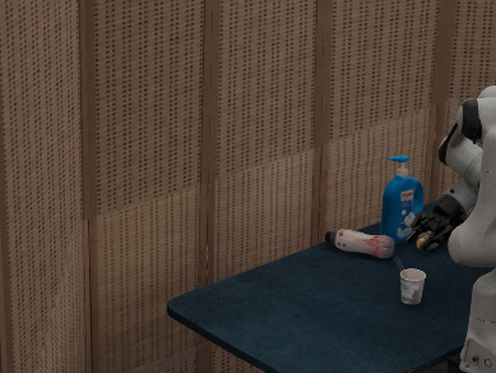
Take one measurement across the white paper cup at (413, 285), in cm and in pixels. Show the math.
Actual span: about 10.0 cm
Edges: (413, 269), (413, 303)
Span in pixels = 303 - 269 = 34 px
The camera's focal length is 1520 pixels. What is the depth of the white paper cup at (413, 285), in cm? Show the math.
Distance = focal length * actual span / span in pixels = 1520 * 10.0 / 34 = 447.1 cm
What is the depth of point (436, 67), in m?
5.233
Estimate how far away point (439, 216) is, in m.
4.310
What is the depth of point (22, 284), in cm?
404.2
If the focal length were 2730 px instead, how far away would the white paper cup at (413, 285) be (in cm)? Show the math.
Distance = focal length * actual span / span in pixels = 2730 * 10.0 / 34 = 802.9 cm
